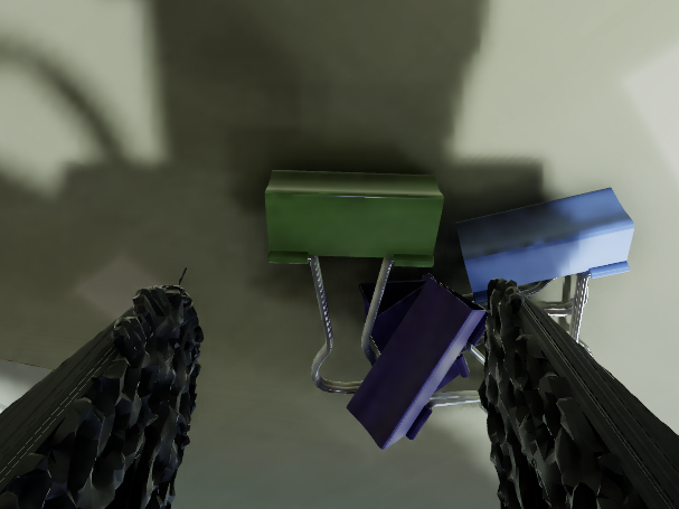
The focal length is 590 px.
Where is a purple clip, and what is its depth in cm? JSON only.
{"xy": [442, 313], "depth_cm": 11.7}
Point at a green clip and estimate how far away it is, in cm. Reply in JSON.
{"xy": [313, 222], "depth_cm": 10.9}
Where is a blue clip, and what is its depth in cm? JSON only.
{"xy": [531, 253], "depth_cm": 11.4}
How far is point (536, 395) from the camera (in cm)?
6.3
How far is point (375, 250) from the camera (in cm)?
11.5
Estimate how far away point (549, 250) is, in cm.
11.4
